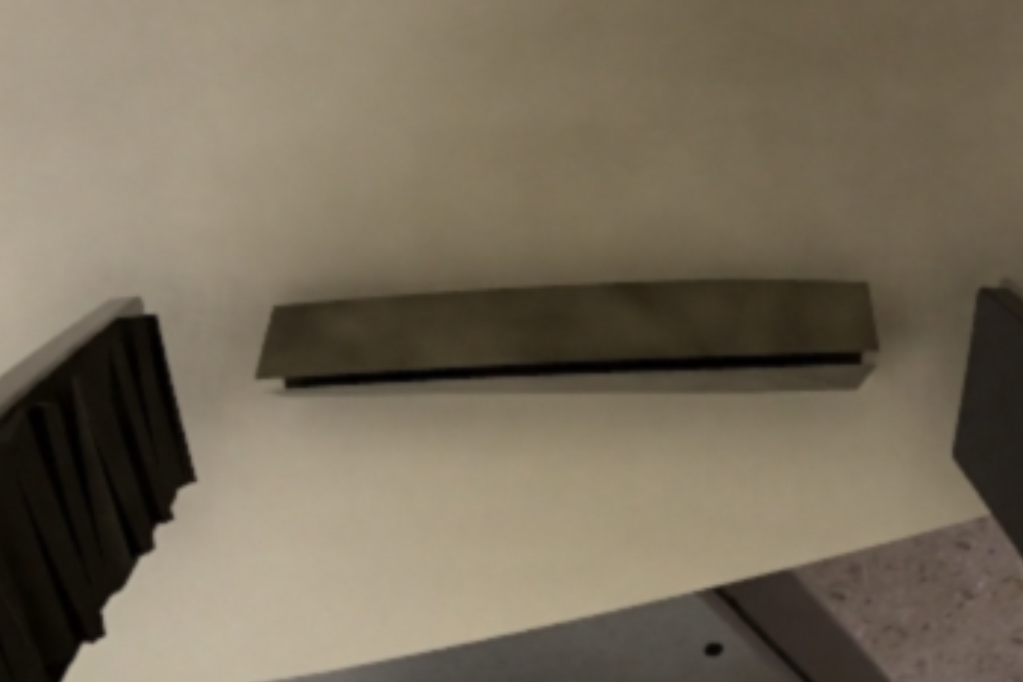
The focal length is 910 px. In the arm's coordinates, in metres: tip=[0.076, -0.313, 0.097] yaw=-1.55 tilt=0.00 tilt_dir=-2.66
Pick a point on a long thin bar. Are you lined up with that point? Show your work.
Long thin bar: at (548, 330)
Going straight down, the gripper lands at: (569, 338)
Offset right in the image ≈ -0.002 m
Offset up in the image ≈ 0.002 m
Image right, in the arm's axes = (cos(yaw), sin(yaw)) = (cos(-1.55), sin(-1.55)) = (0.021, -1.000)
Image up, in the arm's axes = (-sin(yaw), cos(yaw)) = (1.000, 0.021)
Move = offset right × image right + offset up × image up = -0.002 × (0.021, -1.000) + 0.002 × (1.000, 0.021) = (0.002, 0.002) m
New position = tip + move = (0.076, -0.313) + (0.002, 0.002) = (0.078, -0.311) m
Distance to move = √(0.002² + 0.002²) = 0.003 m
Lined up (within 0.02 m)? 0.003 < 0.02, so yes
